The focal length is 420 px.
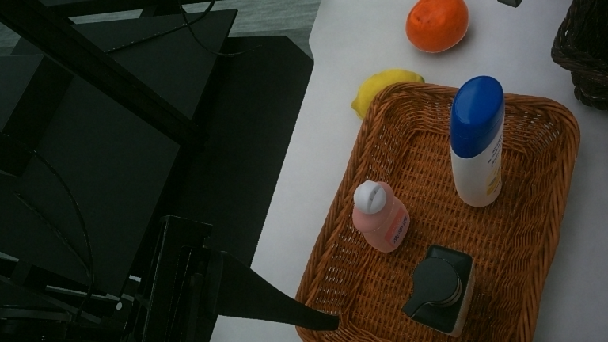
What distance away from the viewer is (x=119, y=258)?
61.1 centimetres

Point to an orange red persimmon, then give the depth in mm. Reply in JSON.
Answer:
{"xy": [432, 27], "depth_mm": 509}

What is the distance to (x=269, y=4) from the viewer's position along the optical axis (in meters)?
1.916

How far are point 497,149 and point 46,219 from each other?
69.8 centimetres

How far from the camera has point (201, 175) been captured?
65.7 centimetres

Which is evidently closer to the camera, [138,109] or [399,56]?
[138,109]

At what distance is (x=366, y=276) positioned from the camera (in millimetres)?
457

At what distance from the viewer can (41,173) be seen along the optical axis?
30.56 inches

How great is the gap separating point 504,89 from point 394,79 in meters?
0.130

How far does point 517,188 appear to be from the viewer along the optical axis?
43.4 cm

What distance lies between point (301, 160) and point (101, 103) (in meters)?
0.443

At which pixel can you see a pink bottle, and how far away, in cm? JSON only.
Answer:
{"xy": [396, 224], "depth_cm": 41.5}

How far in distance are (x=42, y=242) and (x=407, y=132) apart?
0.609 metres

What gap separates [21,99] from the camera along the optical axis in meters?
0.783

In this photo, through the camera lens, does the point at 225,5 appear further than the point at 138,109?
Yes

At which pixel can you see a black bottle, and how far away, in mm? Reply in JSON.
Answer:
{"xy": [452, 283], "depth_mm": 291}

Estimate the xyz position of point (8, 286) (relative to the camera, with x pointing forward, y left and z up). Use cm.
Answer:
(65.6, 45.7, -17.9)

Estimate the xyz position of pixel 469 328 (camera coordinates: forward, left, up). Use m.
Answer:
(0.411, -0.160, -0.153)

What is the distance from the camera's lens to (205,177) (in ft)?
2.138

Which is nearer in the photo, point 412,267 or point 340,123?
point 412,267

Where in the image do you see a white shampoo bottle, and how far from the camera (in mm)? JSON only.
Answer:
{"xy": [480, 175], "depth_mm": 348}
